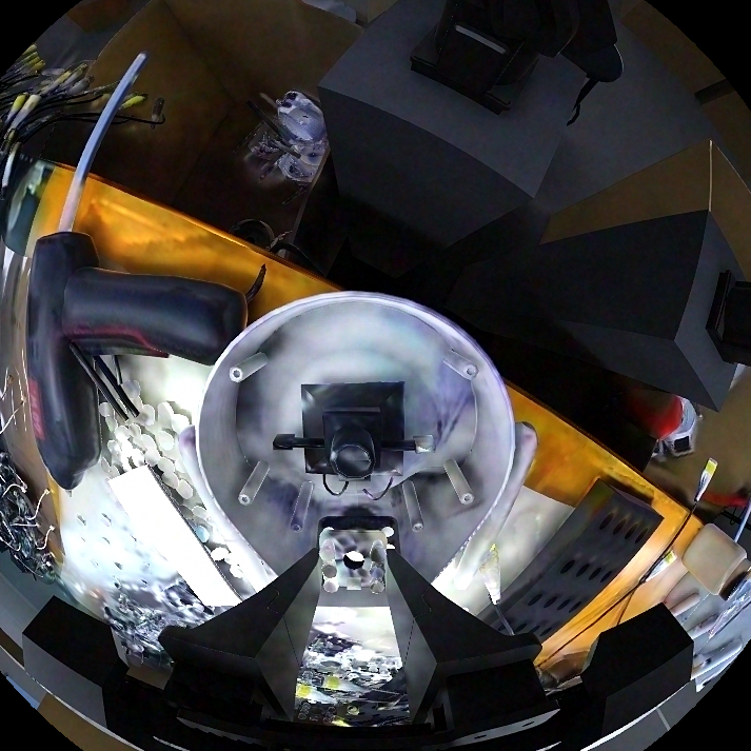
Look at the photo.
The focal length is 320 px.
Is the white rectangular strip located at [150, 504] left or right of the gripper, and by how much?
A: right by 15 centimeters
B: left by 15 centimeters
B: left by 15 centimeters

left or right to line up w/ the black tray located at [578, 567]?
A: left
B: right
B: right

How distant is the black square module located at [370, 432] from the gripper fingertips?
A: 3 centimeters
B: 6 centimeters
B: 6 centimeters

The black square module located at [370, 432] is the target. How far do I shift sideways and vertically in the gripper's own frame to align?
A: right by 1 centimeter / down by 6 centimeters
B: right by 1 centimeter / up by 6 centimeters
B: right by 1 centimeter / up by 6 centimeters

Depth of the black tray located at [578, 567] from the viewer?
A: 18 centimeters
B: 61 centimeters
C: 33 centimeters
A: 18 centimeters

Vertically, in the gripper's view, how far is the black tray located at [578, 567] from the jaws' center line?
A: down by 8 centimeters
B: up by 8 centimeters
A: down by 8 centimeters

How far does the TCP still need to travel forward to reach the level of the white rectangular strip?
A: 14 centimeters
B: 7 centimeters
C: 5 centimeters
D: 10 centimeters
C: 5 centimeters

